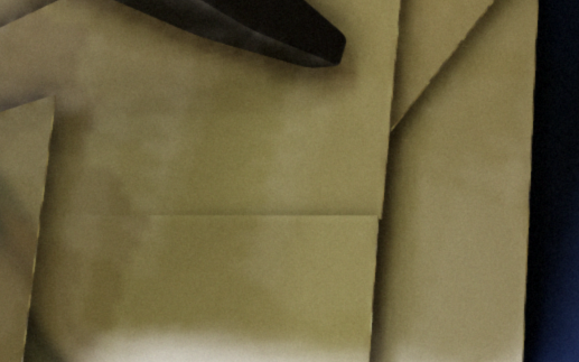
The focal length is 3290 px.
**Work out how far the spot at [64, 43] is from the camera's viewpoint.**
Approx. 455 millimetres

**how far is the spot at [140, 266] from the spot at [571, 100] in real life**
Approx. 62 millimetres

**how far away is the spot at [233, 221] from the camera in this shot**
Approx. 439 millimetres

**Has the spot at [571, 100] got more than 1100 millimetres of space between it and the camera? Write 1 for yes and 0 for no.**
0

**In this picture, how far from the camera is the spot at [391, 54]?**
Approx. 437 millimetres

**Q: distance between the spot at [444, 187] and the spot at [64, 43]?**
Approx. 59 millimetres

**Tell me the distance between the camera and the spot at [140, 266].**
Approx. 442 millimetres

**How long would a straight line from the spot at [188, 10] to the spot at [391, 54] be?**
Approx. 30 millimetres

